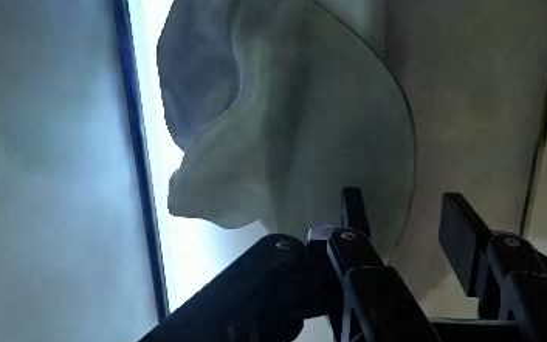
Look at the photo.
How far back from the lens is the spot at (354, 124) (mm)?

176 mm.

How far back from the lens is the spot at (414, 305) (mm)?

85 mm.

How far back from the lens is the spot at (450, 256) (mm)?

151 mm.

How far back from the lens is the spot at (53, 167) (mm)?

500 mm.

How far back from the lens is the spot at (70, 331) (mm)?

570 mm.

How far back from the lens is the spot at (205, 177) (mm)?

232 mm.

